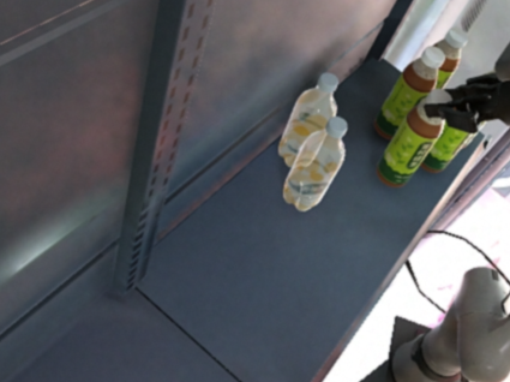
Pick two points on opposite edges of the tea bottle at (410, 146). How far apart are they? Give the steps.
Physical span ≈ 6.1 cm
Opposite edges: (394, 135), (425, 156)
Span in the image = √((425 - 394)² + (156 - 135)²) = 37 px
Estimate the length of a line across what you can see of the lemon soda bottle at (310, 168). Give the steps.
Physical span ≈ 6.5 cm
Opposite edges: (294, 160), (332, 179)
Span in the image = √((332 - 294)² + (179 - 160)²) = 42 px
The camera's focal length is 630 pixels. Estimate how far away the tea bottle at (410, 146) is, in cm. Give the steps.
Distance = focal length × physical span / span in the image = 630 × 6.1 / 37 = 103.9 cm
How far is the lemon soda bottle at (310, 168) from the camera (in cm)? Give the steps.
Distance = focal length × physical span / span in the image = 630 × 6.5 / 42 = 97.5 cm
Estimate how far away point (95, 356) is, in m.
0.812
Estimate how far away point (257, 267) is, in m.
0.959
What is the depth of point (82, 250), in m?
0.692
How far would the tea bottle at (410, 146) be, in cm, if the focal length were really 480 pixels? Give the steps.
Distance = focal length × physical span / span in the image = 480 × 6.1 / 37 = 79.1 cm
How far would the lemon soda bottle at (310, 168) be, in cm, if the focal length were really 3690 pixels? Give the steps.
Distance = focal length × physical span / span in the image = 3690 × 6.5 / 42 = 571.1 cm
